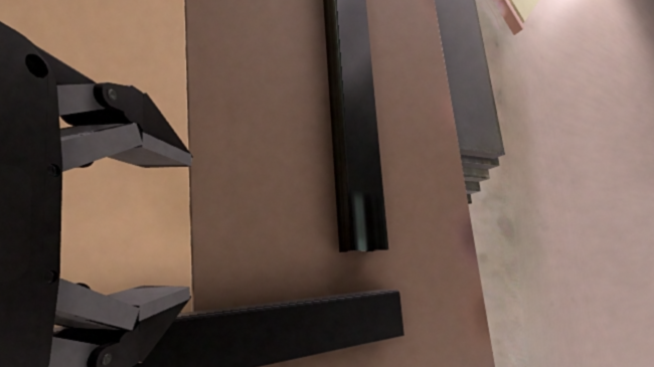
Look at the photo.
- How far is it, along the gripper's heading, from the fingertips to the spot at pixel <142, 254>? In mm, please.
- 37 millimetres
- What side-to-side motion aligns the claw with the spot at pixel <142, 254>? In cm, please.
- Left 4.4 centimetres
